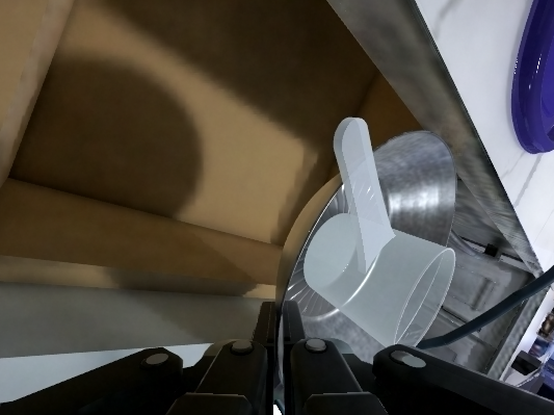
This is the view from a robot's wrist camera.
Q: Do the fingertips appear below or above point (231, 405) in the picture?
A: above
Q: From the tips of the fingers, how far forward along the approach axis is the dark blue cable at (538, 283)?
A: approx. 0.114 m
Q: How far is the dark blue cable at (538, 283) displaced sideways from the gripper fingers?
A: 0.211 m right
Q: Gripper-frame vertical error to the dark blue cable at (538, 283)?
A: 0.011 m down
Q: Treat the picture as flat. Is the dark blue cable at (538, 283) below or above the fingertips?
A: above
